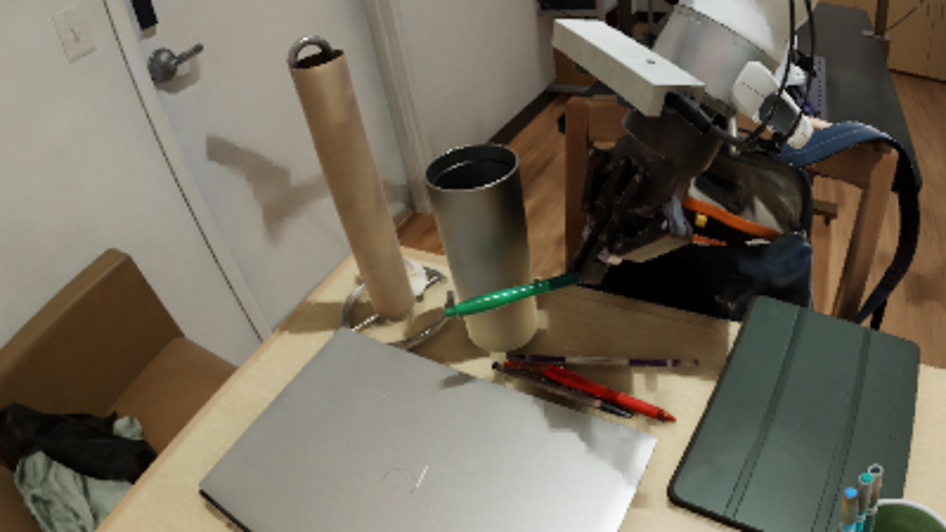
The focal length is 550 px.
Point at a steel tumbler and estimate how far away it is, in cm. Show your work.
Location: (481, 266)
Edges: (437, 230), (524, 207)
Apparent size = √((524 - 437)² + (230 - 207)²) = 90 px
Actual size ≈ 7.5 cm
Distance = focal length · actual size / apparent size = 550 · 7.5 / 90 = 45.8 cm
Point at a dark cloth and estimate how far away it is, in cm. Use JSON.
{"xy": [67, 433], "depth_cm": 74.4}
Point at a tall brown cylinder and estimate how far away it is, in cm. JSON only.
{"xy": [358, 199], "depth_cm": 48.9}
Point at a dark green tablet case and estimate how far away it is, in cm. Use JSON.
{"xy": [814, 388], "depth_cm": 43.0}
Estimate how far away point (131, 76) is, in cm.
97.2
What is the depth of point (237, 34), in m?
1.292
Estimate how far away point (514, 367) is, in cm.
51.0
